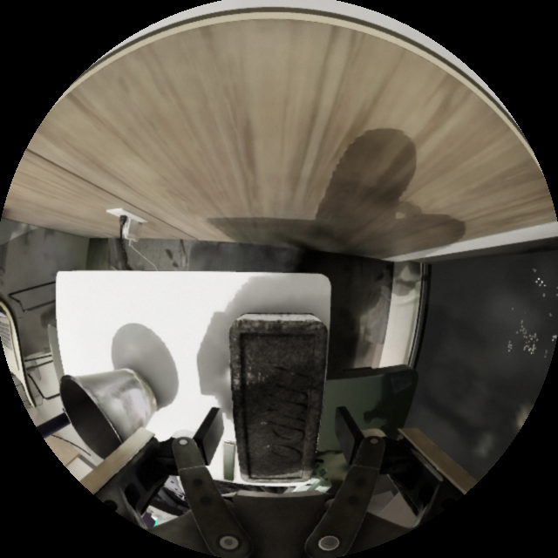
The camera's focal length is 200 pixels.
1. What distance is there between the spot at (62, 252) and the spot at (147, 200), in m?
1.063 meters
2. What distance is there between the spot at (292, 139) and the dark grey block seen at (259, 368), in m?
0.228 meters
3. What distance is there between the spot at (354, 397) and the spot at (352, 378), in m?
0.024 meters
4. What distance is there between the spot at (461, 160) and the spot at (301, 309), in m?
0.259 meters
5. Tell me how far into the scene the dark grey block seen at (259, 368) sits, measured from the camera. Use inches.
3.7 inches
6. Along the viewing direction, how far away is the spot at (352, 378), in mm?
169 millimeters
